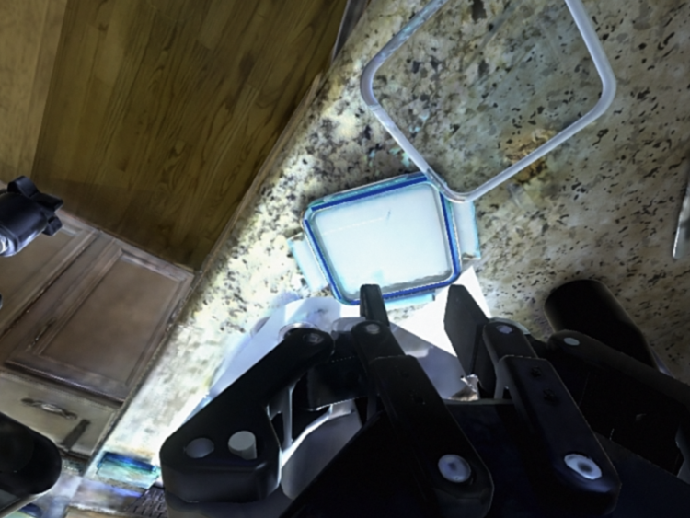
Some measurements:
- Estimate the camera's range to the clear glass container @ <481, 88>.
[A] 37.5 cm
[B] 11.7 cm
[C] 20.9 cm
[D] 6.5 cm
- A
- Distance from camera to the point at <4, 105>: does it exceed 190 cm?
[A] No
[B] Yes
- A
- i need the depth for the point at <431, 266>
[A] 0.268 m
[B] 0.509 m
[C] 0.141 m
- B
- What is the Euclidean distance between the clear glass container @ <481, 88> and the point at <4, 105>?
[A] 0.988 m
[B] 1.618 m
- B
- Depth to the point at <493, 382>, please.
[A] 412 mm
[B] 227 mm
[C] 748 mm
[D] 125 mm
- D
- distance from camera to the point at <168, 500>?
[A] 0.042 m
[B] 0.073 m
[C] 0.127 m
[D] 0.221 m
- B
